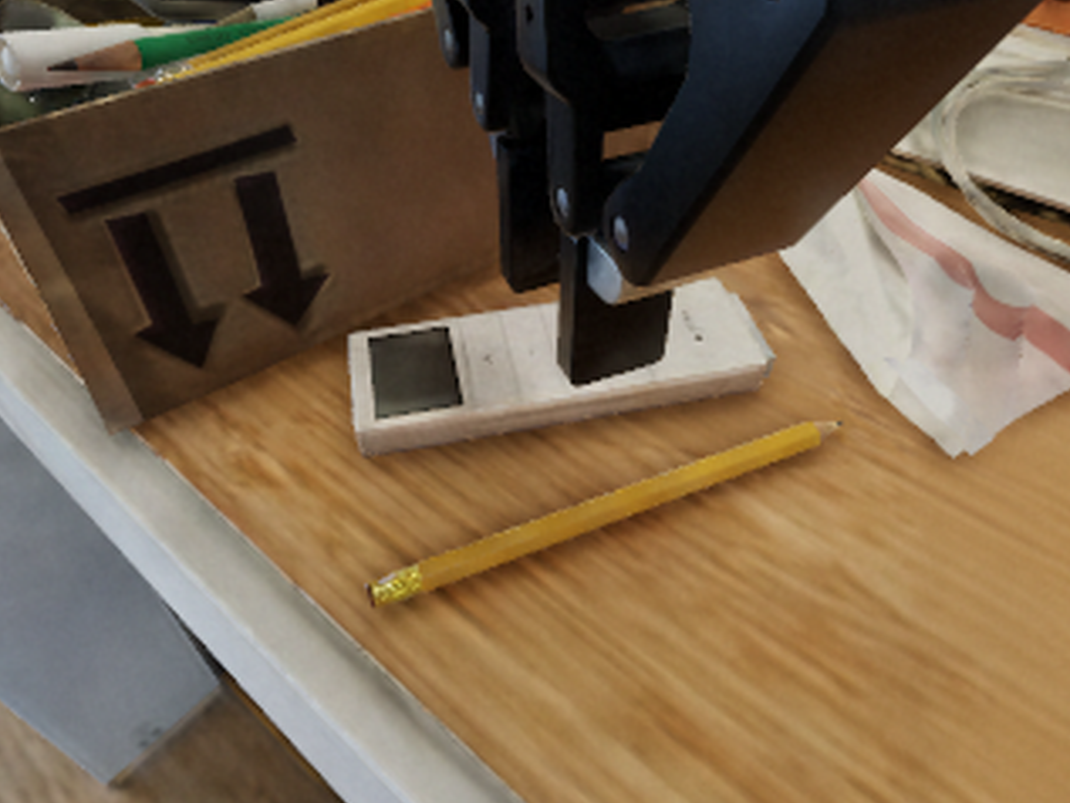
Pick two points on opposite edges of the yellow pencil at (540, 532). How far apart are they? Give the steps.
Physical size ≈ 14.5 cm
Opposite edges: (368, 597), (838, 421)
Size in the image = √((838 - 368)² + (597 - 421)²) = 502 px
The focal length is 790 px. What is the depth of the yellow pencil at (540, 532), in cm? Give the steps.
Depth = focal length × physical size / size in the image = 790 × 14.5 / 502 = 22.8 cm
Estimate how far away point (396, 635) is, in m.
0.201
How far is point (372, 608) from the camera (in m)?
0.206
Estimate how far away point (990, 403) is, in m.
0.250
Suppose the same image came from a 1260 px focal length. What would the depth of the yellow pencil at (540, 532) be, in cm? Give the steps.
Depth = focal length × physical size / size in the image = 1260 × 14.5 / 502 = 36.4 cm
